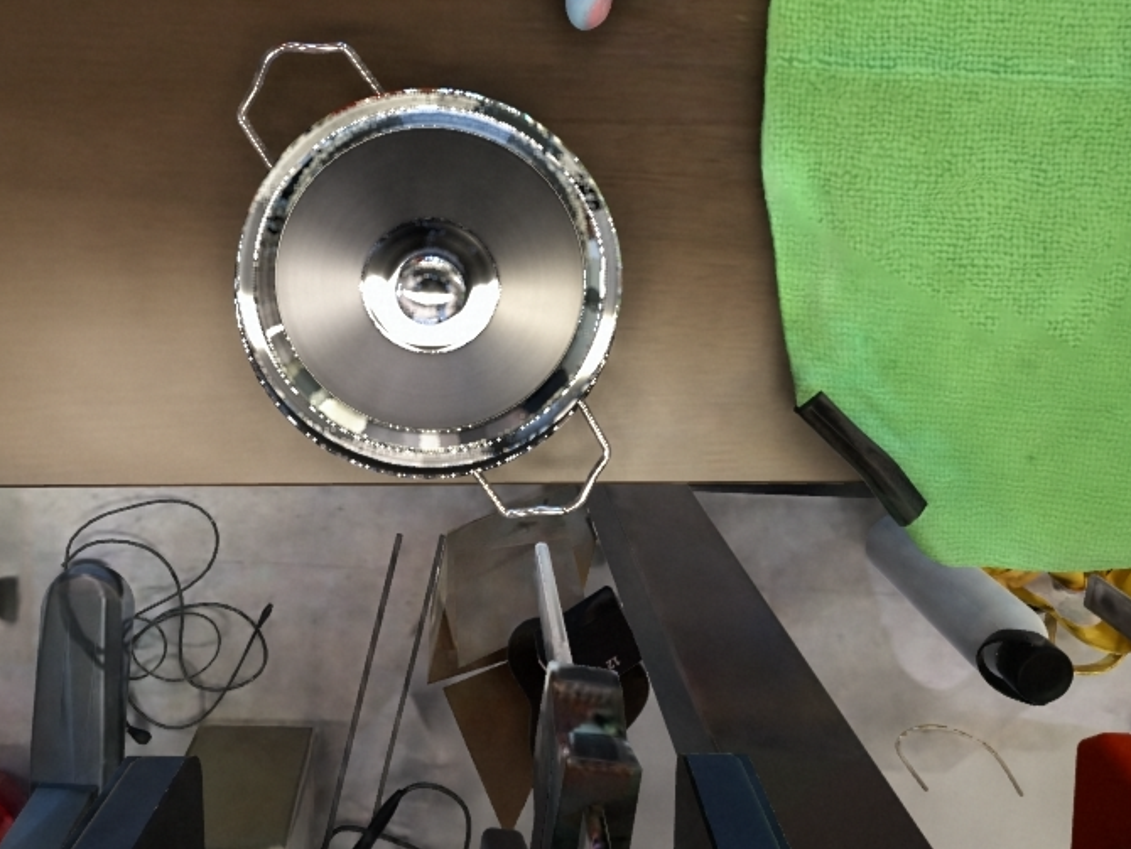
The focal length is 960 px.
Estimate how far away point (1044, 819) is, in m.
1.128
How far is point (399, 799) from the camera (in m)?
1.067
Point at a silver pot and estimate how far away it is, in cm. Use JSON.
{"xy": [297, 419], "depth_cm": 25.4}
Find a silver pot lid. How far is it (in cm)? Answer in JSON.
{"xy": [378, 254], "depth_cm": 24.4}
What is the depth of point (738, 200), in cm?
28.1
